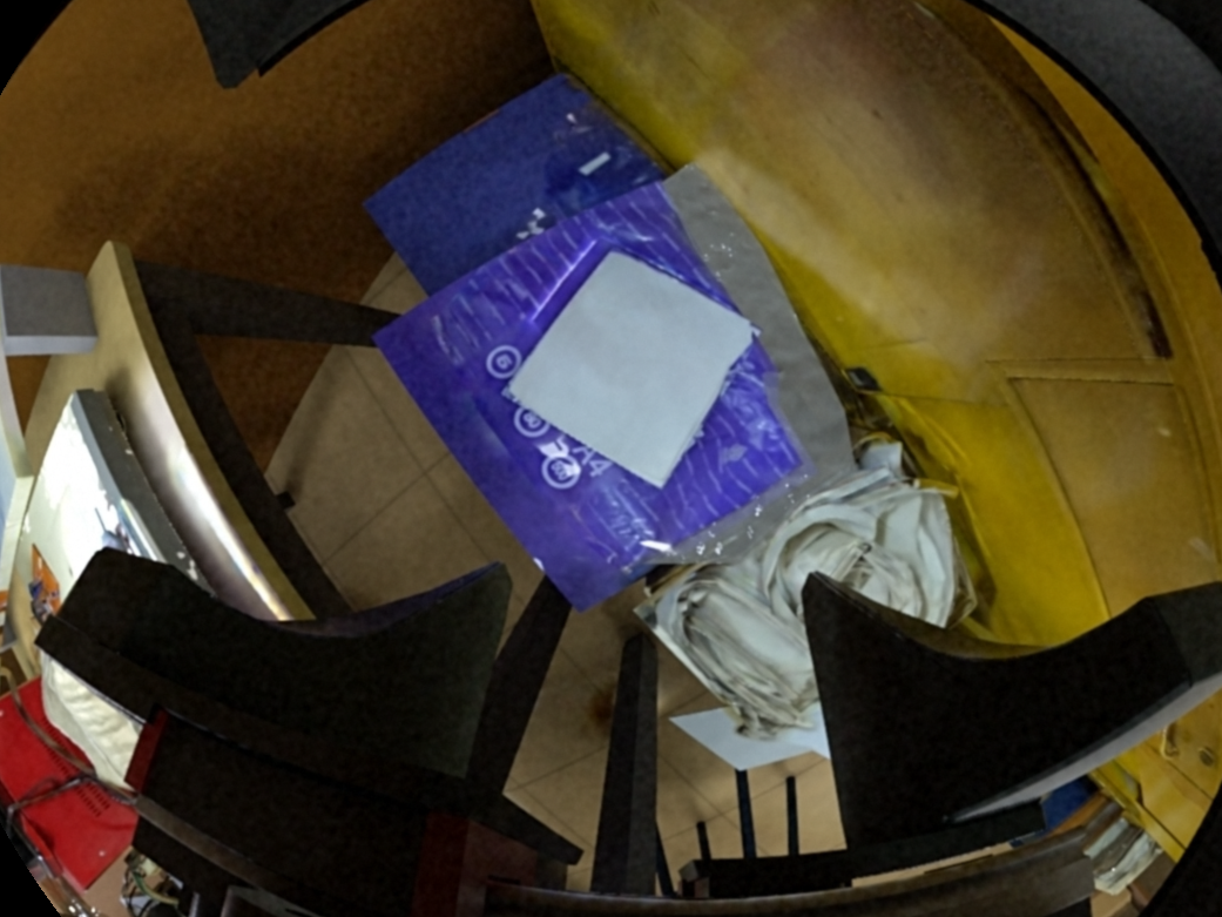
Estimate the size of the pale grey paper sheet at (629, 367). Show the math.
Actual span: about 20.4 cm
Edge pixels: (584, 443), (681, 282)
Apparent span = sqrt((681 - 584)^2 + (443 - 282)^2) = 188 px
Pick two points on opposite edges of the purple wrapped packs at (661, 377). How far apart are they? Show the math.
Actual span: about 40.9 cm
Edge pixels: (483, 496), (786, 294)
Apparent span = sqrt((786 - 483)^2 + (496 - 294)^2) = 364 px
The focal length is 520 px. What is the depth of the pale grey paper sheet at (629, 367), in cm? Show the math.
Depth = focal length * actual span / apparent span = 520 * 20.4 / 188 = 56.4 cm
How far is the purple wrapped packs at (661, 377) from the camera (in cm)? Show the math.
Depth = focal length * actual span / apparent span = 520 * 40.9 / 364 = 58.4 cm
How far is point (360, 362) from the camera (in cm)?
95.1
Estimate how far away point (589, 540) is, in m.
0.564
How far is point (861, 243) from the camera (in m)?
0.364
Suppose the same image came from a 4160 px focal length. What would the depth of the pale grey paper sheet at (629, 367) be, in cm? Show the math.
Depth = focal length * actual span / apparent span = 4160 * 20.4 / 188 = 451.4 cm
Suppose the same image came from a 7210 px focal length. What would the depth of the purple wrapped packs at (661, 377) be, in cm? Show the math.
Depth = focal length * actual span / apparent span = 7210 * 40.9 / 364 = 810.1 cm
